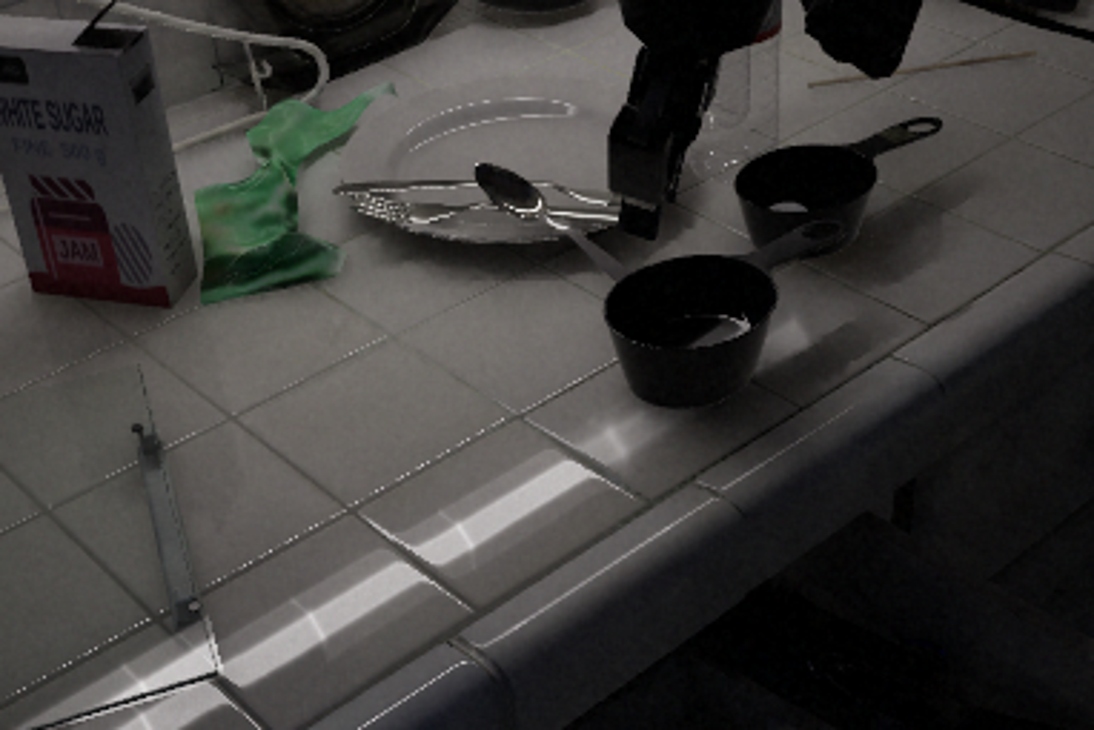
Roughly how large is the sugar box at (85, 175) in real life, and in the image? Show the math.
Physical size ≈ 17.1 cm
Edges: (54, 20), (111, 302)
Size in pixels = sqrt((111 - 54)^2 + (302 - 20)^2) = 288 px
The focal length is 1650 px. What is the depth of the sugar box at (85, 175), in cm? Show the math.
Depth = focal length * physical size / size in pixels = 1650 * 17.1 / 288 = 98.0 cm
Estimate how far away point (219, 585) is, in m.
0.794
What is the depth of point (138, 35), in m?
0.925
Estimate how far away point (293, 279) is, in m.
1.013
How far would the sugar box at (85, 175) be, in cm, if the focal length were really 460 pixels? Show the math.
Depth = focal length * physical size / size in pixels = 460 * 17.1 / 288 = 27.3 cm
